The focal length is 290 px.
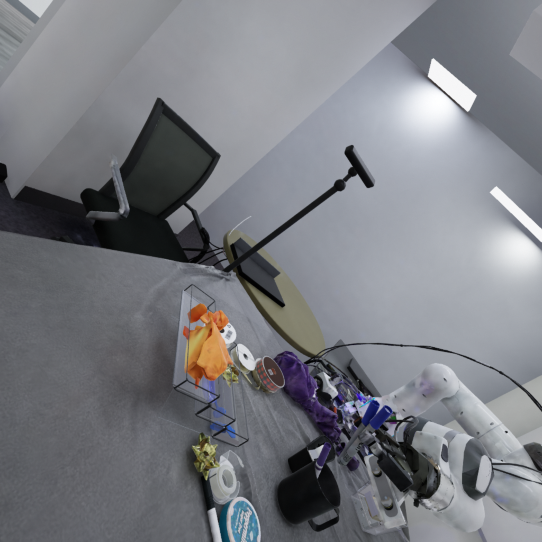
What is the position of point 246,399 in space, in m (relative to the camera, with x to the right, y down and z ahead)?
(-0.059, 0.315, 0.708)

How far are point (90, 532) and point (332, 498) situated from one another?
1.474 feet

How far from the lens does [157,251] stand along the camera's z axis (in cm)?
135.8

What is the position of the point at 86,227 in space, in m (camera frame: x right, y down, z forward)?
(-1.143, -0.271, 1.785)

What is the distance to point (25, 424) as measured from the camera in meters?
0.33

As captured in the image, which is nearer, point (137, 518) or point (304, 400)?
point (137, 518)

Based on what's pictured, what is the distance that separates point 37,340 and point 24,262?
14.4cm

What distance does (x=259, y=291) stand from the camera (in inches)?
55.08

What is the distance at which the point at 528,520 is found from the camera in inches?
26.14

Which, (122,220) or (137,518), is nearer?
(137,518)

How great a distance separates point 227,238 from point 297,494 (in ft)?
3.89

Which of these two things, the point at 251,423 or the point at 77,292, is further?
the point at 251,423

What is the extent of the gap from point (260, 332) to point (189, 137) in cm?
100.2

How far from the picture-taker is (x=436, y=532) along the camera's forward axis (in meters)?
1.48

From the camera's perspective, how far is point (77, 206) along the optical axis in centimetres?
171.5

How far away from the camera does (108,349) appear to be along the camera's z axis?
48.7 cm

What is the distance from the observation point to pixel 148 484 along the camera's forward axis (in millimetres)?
402
